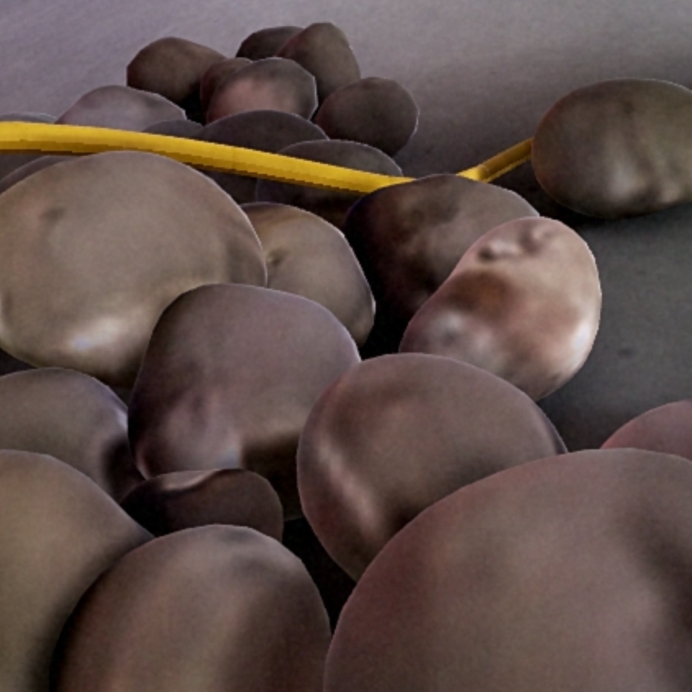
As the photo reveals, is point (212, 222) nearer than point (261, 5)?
Yes

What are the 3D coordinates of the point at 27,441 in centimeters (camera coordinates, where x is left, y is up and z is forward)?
(4.7, -1.4, 12.1)

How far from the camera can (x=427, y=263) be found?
0.17m

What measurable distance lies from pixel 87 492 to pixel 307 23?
42.9 cm

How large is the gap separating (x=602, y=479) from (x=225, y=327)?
0.269ft

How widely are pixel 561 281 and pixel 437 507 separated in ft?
0.26

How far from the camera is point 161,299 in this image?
140 millimetres

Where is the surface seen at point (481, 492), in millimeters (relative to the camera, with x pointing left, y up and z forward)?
(-11, -12, 63)

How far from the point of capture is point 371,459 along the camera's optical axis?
8.5 cm

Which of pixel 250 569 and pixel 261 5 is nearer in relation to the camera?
pixel 250 569

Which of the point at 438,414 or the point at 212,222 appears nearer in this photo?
the point at 438,414

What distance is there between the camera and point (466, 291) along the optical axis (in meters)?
0.14

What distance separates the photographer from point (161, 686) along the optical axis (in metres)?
0.07

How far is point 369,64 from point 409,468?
32.5 cm

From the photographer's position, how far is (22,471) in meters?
0.09

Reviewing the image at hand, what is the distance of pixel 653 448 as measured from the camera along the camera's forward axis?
0.311 feet

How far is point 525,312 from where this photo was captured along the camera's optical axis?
5.20 inches
